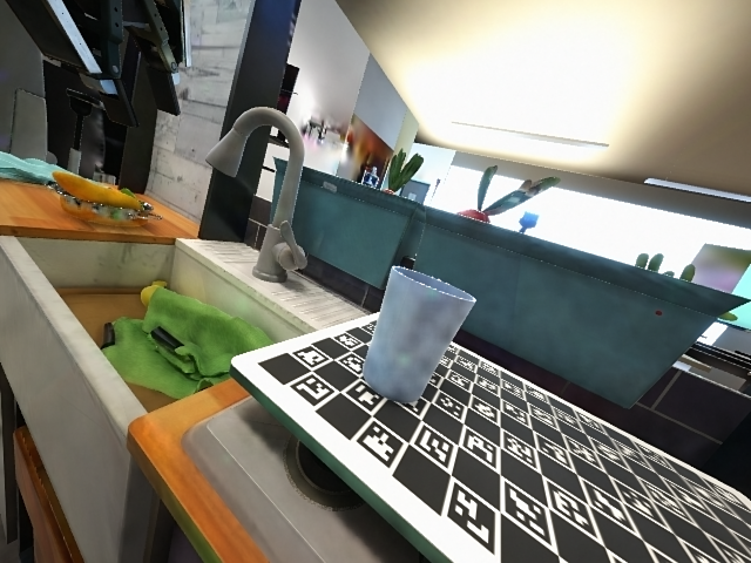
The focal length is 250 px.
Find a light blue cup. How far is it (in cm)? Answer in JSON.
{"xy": [420, 331], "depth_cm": 12.3}
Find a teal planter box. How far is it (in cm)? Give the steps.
Location: (615, 334)
Edges: (552, 372), (587, 252)
Size in pixels = √((587 - 552)² + (372 - 252)²) = 125 px
Real size ≈ 12.0 cm
Depth = focal length · real size / size in pixels = 250 · 12.0 / 125 = 24.0 cm
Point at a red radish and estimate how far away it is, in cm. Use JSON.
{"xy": [500, 205], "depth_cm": 27.6}
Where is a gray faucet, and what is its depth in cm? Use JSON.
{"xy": [230, 156], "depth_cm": 32.6}
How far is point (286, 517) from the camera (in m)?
0.098
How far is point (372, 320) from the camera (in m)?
0.242
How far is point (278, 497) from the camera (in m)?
0.104
